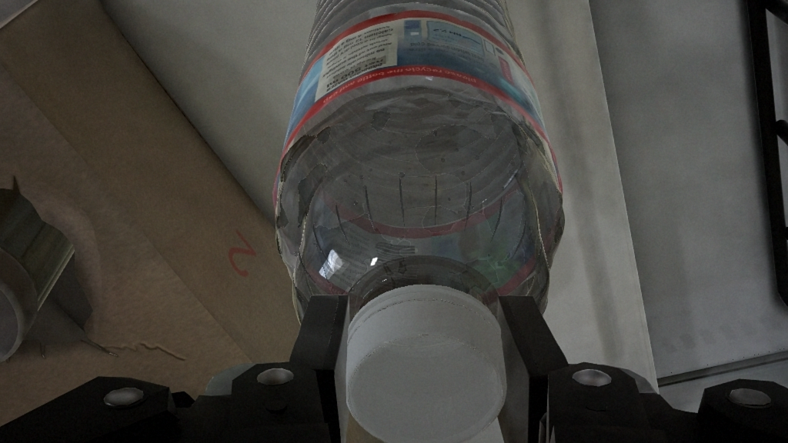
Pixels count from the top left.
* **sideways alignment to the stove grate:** 15.6 cm to the right
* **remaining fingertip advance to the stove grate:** 22.7 cm
